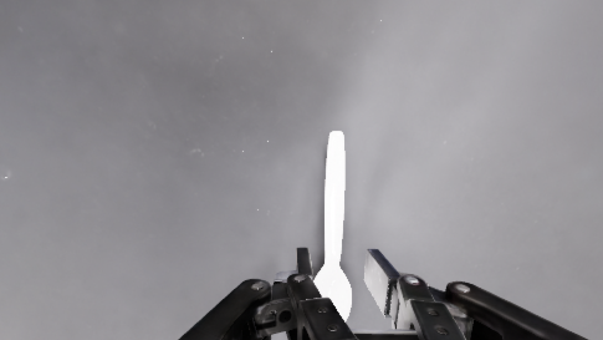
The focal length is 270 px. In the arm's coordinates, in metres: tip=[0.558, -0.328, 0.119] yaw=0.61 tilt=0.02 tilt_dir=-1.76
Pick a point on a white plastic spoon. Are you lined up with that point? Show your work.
White plastic spoon: pixel (337, 293)
Going straight down, the gripper lands at: (330, 249)
Error right in the picture: about 0.008 m
Error up in the picture: about -0.039 m
Picture right, in the arm's axes = (cos(yaw), sin(yaw)) = (cos(0.61), sin(0.61)) = (0.820, 0.573)
Picture up, in the arm's axes = (-sin(yaw), cos(yaw)) = (-0.573, 0.820)
Move = error right * picture right + error up * picture up = 0.008 * (0.820, 0.573) + (-0.039) * (-0.573, 0.820) = (0.029, -0.027) m
New position = tip + move = (0.558, -0.328) + (0.029, -0.027) = (0.587, -0.355) m
Length of the move = sqrt(0.029^2 + (-0.027)^2) = 0.040 m
Lined up (within 0.02 m)? 0.040 >= 0.02, so no
